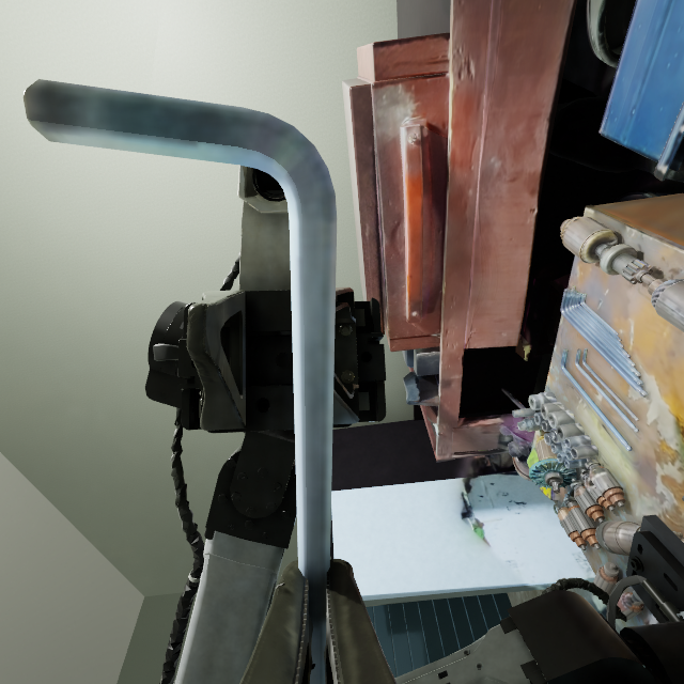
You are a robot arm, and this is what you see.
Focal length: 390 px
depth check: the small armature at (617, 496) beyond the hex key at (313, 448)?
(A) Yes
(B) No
(A)
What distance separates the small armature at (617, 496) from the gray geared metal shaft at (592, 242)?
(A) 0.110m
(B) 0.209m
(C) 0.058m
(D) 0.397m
(D)
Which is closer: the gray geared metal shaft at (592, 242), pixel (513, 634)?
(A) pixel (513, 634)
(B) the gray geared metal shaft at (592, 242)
(A)
